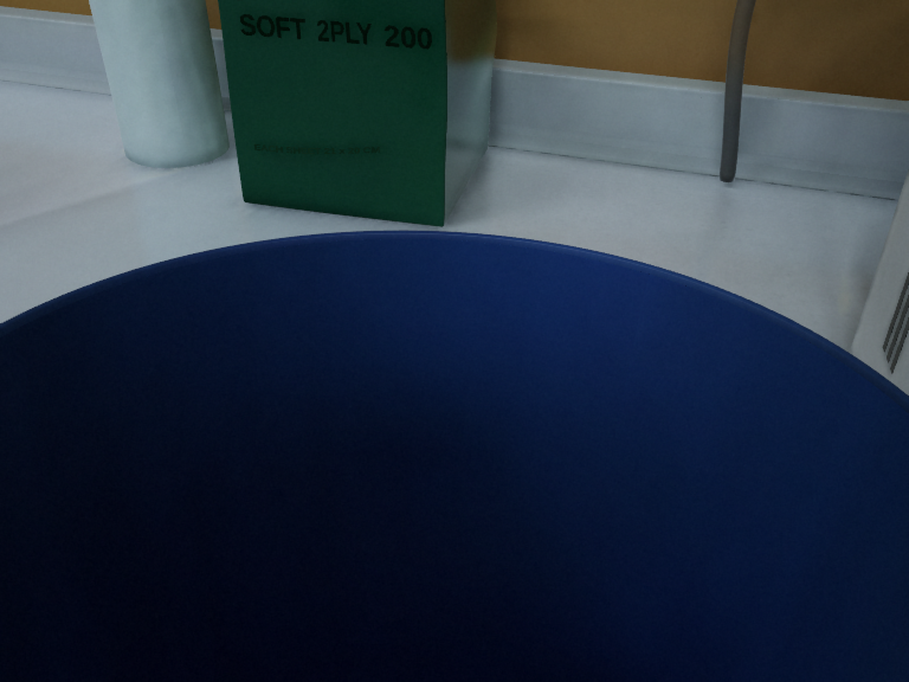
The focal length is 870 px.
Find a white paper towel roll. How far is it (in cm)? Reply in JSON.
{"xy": [179, 64], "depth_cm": 49.1}
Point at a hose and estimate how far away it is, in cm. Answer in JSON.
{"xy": [729, 171], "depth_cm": 50.1}
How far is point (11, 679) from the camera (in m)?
0.085
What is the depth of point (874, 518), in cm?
7.8
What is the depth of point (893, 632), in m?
0.074
